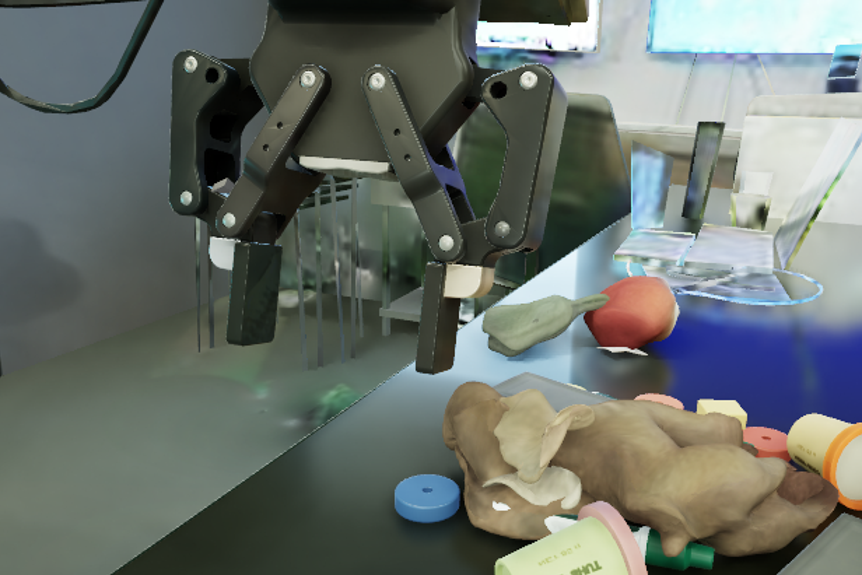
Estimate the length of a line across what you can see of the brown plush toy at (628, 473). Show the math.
Actual size ≈ 21.2 cm
Opposite edges: (456, 454), (838, 498)
Apparent size = √((838 - 456)² + (498 - 454)²) = 385 px
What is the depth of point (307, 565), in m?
0.365
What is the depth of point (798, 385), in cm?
62.5
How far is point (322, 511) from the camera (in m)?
0.412
